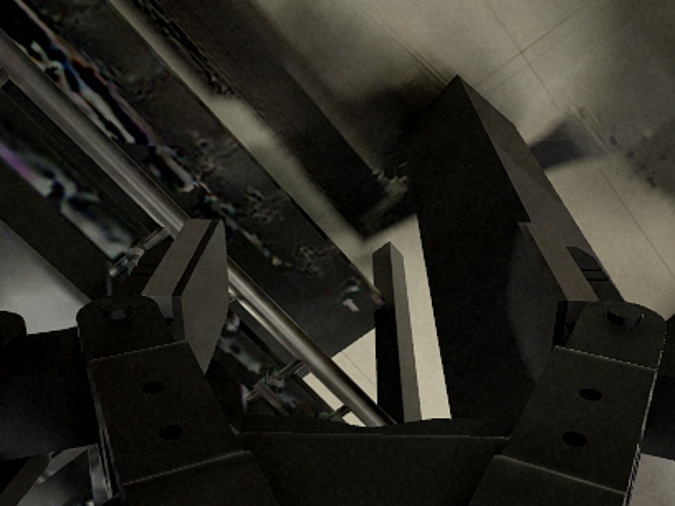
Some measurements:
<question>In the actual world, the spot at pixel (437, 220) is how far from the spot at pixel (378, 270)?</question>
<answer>A straight line from the spot at pixel (437, 220) to the spot at pixel (378, 270) would be 439 mm long.</answer>
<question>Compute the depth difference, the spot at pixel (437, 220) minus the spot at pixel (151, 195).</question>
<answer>The front-to-back separation from the spot at pixel (151, 195) back to the spot at pixel (437, 220) is 348 mm.</answer>
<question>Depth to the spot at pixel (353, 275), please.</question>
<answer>The spot at pixel (353, 275) appears at a camera distance of 1229 mm.</answer>
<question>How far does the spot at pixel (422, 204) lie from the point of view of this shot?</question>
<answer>The camera is separated from the spot at pixel (422, 204) by 1031 mm.</answer>
